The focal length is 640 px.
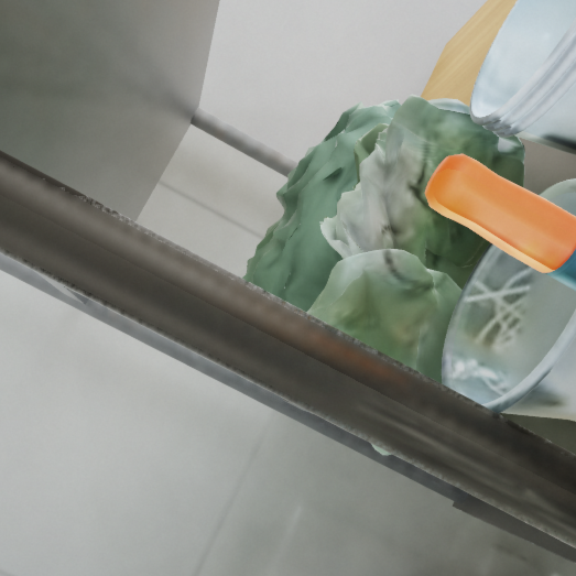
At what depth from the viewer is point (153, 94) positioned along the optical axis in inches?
31.71

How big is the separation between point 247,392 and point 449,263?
725 mm

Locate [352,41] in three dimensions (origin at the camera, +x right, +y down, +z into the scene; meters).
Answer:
(0.149, -0.565, 1.456)

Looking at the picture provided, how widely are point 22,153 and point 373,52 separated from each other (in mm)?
1160

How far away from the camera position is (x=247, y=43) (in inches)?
55.16

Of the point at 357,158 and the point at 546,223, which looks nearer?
the point at 546,223

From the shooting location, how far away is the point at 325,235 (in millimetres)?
687

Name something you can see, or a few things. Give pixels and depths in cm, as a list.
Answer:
- pole [550, 226]: 29.8 cm

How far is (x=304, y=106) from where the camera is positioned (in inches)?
55.65

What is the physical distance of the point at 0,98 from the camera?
1.251 ft

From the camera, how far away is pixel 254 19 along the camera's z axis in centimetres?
141.1

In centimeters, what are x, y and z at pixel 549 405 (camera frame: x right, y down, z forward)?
(15.2, 6.9, 37.9)

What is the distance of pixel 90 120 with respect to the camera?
0.594 m

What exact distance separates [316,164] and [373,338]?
0.409 meters

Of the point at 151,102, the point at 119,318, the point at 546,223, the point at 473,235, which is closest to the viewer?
the point at 546,223

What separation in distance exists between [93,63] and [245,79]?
36.27 inches

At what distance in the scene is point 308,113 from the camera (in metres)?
1.414

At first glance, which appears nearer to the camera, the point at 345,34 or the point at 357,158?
the point at 357,158
